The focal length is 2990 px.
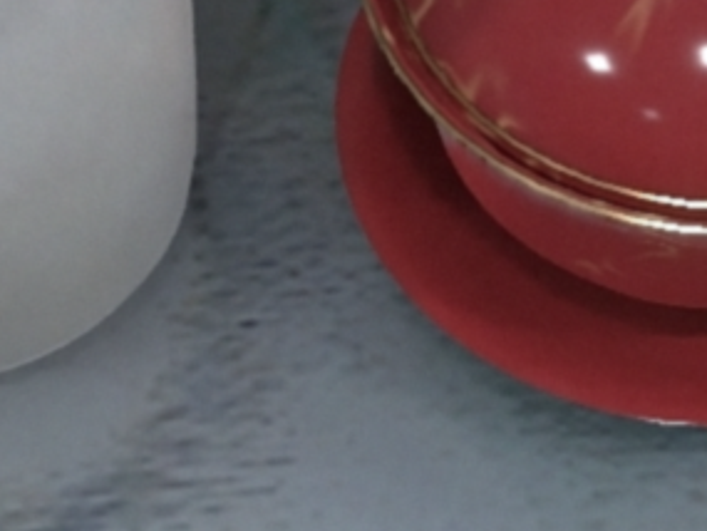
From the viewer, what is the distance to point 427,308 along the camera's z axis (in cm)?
46.1

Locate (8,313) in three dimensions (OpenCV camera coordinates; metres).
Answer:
(-0.053, 0.007, 0.457)

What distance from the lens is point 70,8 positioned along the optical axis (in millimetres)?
412

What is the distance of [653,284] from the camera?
0.444 m

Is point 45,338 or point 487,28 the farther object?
point 45,338

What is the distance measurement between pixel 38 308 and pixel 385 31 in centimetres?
7.2

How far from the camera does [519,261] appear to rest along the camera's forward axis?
480mm

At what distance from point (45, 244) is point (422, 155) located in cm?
7.3

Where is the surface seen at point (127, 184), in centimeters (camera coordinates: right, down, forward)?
(-3.4, -1.2, 45.1)

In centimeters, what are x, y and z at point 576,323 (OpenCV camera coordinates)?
(3.5, 0.9, 47.2)

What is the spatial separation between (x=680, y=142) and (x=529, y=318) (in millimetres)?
65

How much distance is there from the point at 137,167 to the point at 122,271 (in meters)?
0.024

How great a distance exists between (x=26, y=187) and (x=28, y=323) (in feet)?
0.121

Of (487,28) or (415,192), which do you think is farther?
(415,192)

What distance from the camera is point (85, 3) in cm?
41.4

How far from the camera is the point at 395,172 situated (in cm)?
48.2

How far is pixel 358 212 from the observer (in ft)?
1.547

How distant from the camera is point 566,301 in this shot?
47.6 cm

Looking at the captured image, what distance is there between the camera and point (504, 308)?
471 mm
